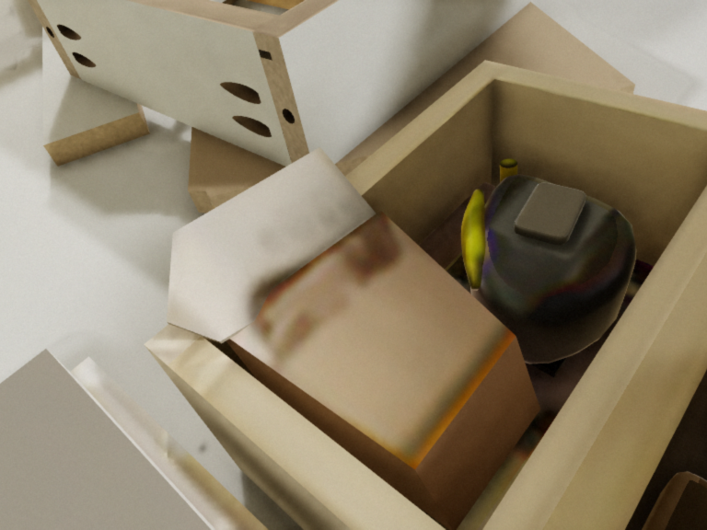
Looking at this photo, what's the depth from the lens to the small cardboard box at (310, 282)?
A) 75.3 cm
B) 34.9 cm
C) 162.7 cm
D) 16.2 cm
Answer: D) 16.2 cm
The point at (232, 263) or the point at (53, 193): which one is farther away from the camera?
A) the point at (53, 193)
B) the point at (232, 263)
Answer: A) the point at (53, 193)
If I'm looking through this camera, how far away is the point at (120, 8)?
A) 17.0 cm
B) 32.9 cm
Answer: B) 32.9 cm
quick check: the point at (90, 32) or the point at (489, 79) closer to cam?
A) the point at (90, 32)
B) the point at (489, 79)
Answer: B) the point at (489, 79)
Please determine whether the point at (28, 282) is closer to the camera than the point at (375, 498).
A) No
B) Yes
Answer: A) No
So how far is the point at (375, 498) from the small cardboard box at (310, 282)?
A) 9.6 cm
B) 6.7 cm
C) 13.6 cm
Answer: B) 6.7 cm
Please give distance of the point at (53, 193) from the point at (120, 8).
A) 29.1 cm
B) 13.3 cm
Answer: B) 13.3 cm
